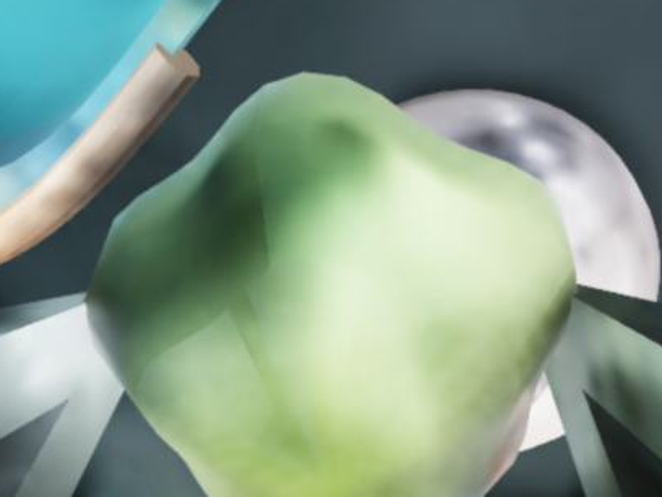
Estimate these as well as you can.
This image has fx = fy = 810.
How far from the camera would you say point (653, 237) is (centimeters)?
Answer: 24.7
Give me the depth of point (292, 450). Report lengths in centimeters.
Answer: 7.4
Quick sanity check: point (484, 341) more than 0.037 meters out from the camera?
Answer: yes
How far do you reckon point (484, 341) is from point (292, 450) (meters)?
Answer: 0.020
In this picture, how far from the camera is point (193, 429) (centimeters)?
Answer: 7.8
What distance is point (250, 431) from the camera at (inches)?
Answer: 2.9
